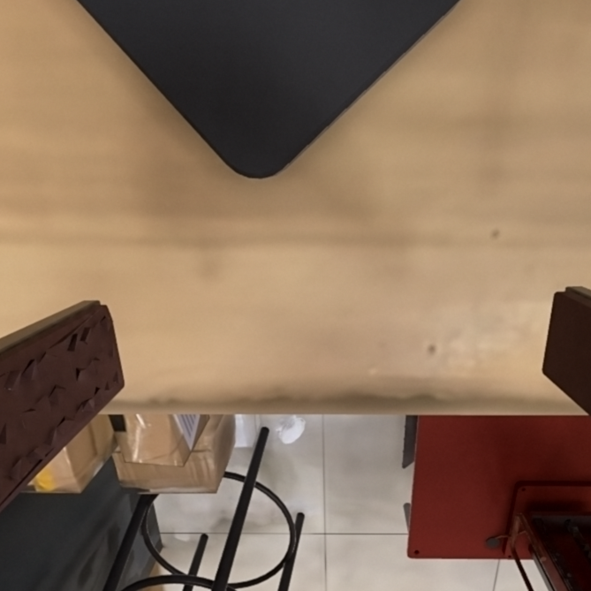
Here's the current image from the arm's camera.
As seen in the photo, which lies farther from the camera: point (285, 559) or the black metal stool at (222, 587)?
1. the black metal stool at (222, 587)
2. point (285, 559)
2
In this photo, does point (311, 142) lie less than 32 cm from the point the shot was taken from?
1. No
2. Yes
2
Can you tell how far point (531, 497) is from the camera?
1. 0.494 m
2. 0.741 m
2
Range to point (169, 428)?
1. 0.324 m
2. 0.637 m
2
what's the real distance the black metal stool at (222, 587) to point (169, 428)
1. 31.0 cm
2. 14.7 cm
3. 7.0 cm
1
